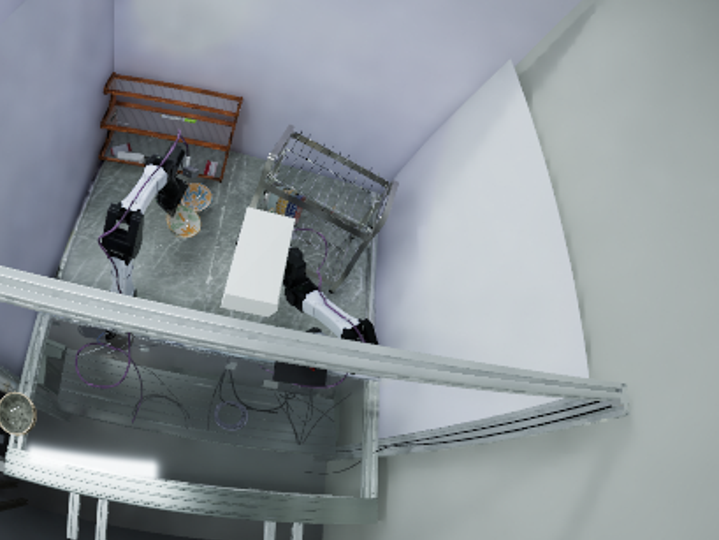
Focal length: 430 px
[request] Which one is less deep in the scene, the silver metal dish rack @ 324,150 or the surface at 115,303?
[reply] The surface at 115,303.
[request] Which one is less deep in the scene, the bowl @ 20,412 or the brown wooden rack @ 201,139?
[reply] The bowl.
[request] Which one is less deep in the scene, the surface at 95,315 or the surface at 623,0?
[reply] The surface at 95,315.
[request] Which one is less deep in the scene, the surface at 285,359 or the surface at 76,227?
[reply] The surface at 285,359.
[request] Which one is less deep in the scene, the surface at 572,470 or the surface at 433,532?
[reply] The surface at 572,470.
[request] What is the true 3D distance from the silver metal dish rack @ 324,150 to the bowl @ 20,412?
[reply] About 126.2 centimetres.
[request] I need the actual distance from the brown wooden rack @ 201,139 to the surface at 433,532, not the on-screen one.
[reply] About 152.2 centimetres.
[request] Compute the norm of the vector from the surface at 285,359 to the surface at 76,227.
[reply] About 130.6 centimetres.
